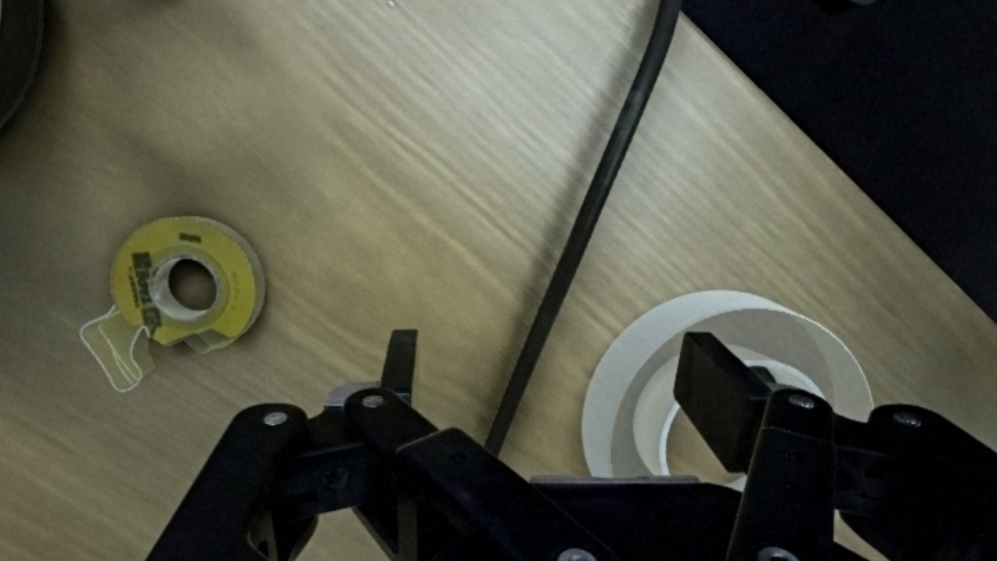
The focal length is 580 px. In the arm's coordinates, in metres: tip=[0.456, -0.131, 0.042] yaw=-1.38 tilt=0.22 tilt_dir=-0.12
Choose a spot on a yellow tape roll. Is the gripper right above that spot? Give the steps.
Yellow tape roll: pixel (118, 356)
Spot straight below the gripper: (495, 299)
Offset right in the picture ≈ -0.157 m
Offset up in the picture ≈ -0.021 m
Picture right, in the arm's axes = (cos(yaw), sin(yaw)) = (cos(-1.38), sin(-1.38)) = (0.190, -0.982)
Picture up, in the arm's axes = (-sin(yaw), cos(yaw)) = (0.982, 0.190)
Move = offset right × picture right + offset up × picture up = -0.157 × (0.190, -0.982) + (-0.021) × (0.982, 0.190) = (-0.050, 0.150) m
Goal = tip + move = (0.456, -0.131) + (-0.050, 0.150) = (0.406, 0.019) m
Length of the move = √((-0.050)² + 0.150²) = 0.158 m
Lined up (within 0.02 m)? 0.158 ≥ 0.02, so no
